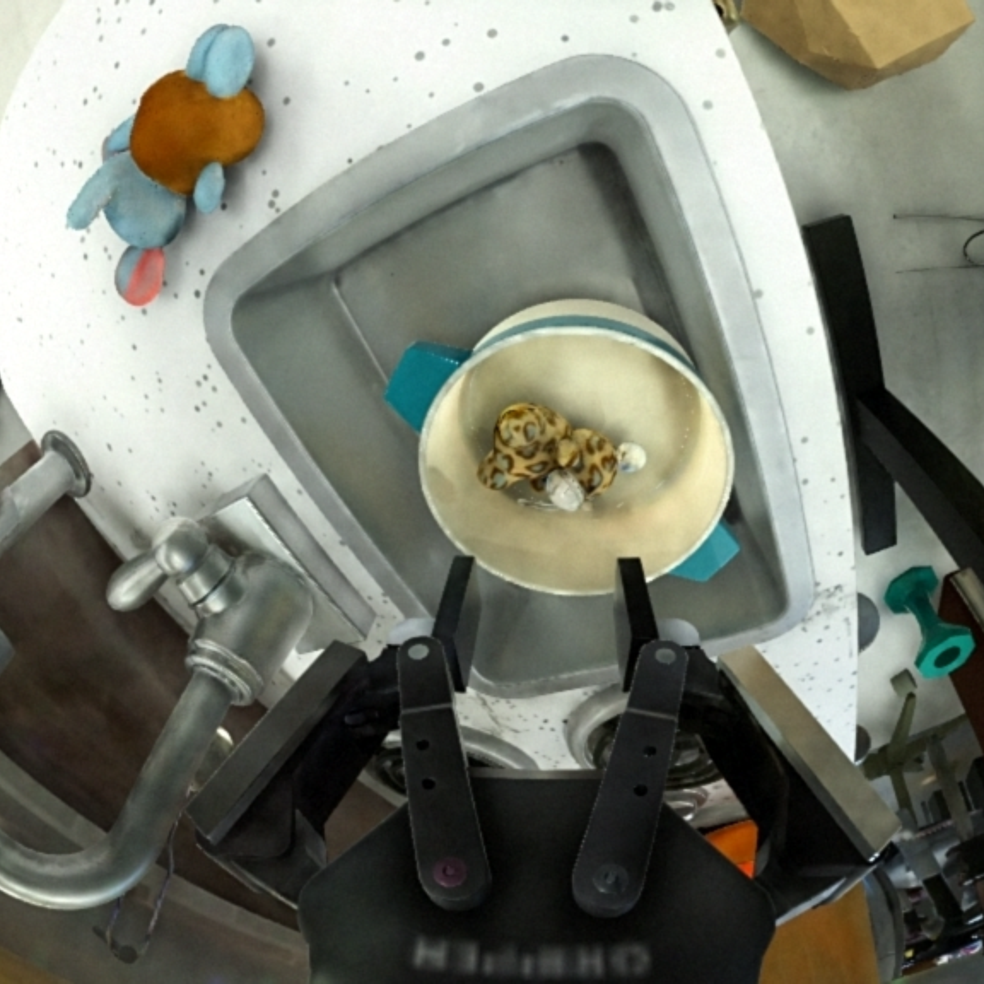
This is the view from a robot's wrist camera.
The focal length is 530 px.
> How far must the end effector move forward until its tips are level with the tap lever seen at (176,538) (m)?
0.007
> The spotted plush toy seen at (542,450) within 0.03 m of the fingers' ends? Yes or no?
No.
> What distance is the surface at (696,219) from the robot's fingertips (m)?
0.120
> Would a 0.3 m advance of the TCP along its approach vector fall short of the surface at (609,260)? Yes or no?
No.
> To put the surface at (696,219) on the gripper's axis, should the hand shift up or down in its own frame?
up
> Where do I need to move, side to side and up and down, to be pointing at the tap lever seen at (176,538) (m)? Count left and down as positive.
(0.144, -0.007)
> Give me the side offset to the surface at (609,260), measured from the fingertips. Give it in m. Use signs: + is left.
-0.025
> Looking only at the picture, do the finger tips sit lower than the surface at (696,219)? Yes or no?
Yes.
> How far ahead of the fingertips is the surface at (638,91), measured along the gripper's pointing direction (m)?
0.027
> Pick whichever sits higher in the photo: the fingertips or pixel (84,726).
The fingertips.
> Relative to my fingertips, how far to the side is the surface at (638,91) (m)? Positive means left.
-0.026
